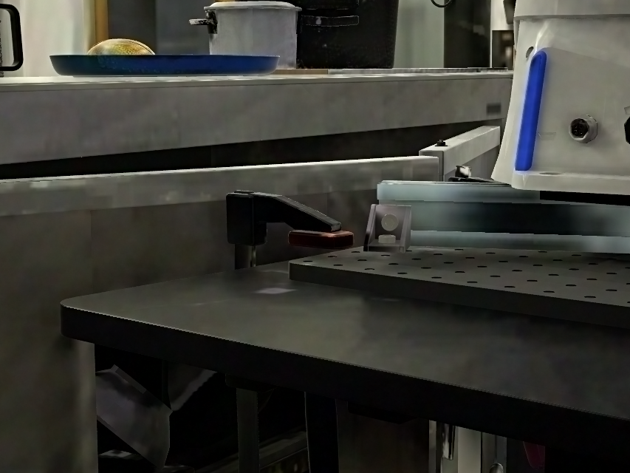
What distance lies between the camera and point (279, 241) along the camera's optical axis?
0.939m

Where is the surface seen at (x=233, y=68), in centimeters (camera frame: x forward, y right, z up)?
(124.6, -8.2, 17.0)

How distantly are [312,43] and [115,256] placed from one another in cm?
89.4

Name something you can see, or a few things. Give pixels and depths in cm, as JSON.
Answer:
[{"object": "white paper clipboard", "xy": [417, 71], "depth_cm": 146.9}, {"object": "blue plate", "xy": [120, 61], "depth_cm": 121.7}]

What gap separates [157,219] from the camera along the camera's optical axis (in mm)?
879

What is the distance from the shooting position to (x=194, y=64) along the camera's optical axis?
48.10 inches

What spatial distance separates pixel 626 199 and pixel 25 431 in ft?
1.403

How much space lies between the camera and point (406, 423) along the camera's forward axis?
102.9cm

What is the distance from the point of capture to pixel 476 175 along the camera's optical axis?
51.47 inches

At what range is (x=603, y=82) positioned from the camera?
75.7 centimetres

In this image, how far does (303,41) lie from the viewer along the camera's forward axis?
1.698 metres

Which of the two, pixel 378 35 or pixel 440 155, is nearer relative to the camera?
pixel 440 155

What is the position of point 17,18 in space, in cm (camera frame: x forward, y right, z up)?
(97.0, -23.6, 17.2)

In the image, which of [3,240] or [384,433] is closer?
[3,240]

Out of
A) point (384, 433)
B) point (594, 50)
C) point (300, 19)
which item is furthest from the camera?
point (300, 19)

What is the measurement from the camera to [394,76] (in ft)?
4.173

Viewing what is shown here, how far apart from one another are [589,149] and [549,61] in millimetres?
60

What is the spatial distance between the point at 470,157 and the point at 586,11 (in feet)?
1.605
